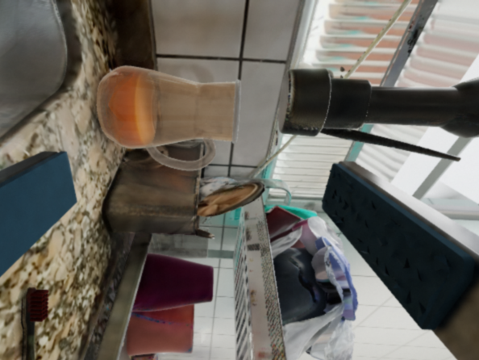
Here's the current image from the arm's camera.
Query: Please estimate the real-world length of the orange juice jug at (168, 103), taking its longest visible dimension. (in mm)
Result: I'd put the orange juice jug at (168, 103) at 173 mm.
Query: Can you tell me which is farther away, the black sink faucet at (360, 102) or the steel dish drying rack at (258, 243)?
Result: That would be the steel dish drying rack.
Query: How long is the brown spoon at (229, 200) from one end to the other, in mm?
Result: It comes to about 94 mm.
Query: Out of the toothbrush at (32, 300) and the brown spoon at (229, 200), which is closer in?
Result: The toothbrush is the nearer one.
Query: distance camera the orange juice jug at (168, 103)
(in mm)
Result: Approximately 303 mm.
